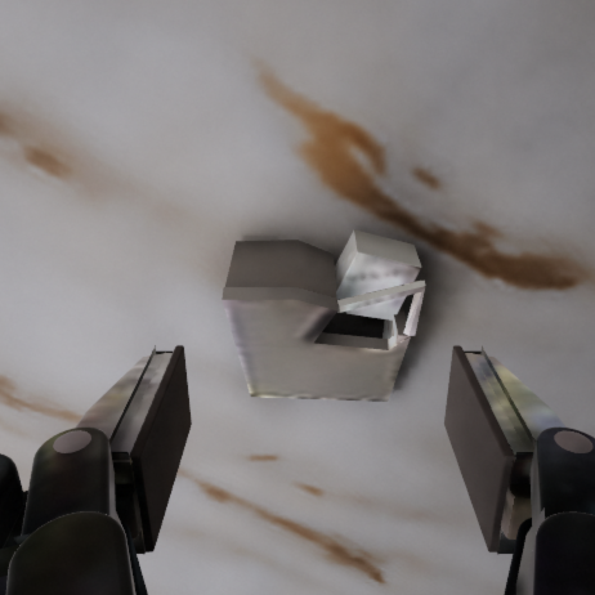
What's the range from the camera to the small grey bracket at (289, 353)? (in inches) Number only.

6.6

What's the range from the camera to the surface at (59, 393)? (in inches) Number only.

8.0

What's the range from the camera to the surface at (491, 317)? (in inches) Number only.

7.3

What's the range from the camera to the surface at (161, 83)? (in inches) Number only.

5.9

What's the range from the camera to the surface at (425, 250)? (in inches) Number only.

6.8

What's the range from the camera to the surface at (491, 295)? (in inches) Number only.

7.1

